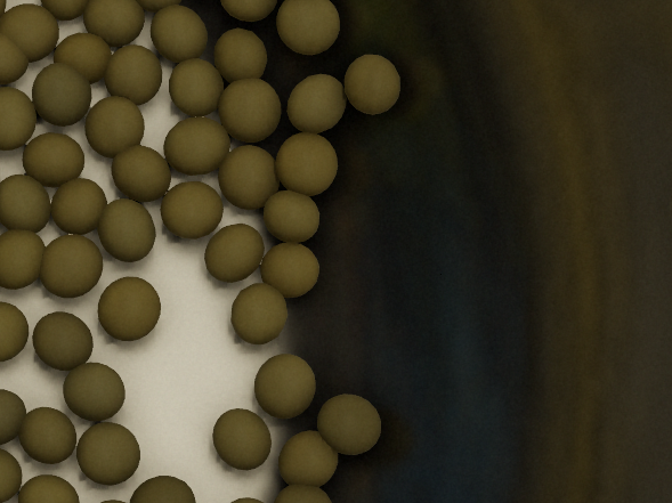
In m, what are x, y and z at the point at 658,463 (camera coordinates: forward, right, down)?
(0.538, 0.037, 0.024)

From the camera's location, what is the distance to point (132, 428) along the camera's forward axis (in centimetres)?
57.5

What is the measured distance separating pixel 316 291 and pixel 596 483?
4.7 cm

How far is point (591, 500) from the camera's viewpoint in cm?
55.3

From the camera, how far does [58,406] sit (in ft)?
1.885

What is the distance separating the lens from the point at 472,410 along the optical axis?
568mm

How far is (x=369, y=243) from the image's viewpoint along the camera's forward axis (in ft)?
1.891

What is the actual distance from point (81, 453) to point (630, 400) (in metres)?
0.068

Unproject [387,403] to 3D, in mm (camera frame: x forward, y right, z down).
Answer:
(573, 6, 18)

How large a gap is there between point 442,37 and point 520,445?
0.051 m

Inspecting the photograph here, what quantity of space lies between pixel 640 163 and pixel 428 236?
0.037 meters

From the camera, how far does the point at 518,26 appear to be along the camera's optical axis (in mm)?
565

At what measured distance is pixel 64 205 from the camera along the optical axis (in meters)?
0.572

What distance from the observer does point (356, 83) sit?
1.872ft

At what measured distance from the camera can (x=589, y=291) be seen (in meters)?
0.559

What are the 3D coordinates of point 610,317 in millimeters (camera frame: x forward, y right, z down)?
(555, 32, 8)

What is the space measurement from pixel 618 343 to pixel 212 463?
55 mm
